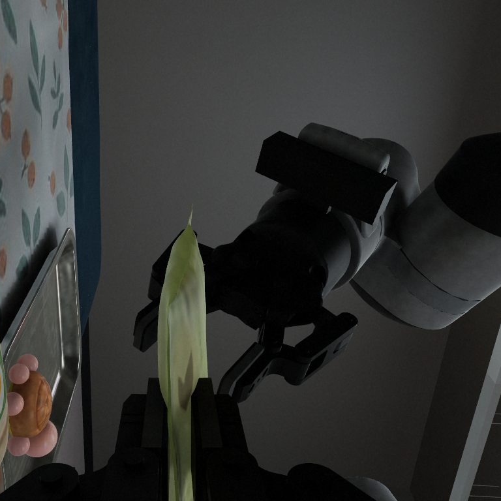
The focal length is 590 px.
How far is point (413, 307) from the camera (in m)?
0.486
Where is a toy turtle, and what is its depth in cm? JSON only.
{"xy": [38, 435], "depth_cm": 45.6}
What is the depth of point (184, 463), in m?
0.166
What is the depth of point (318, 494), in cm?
12.9
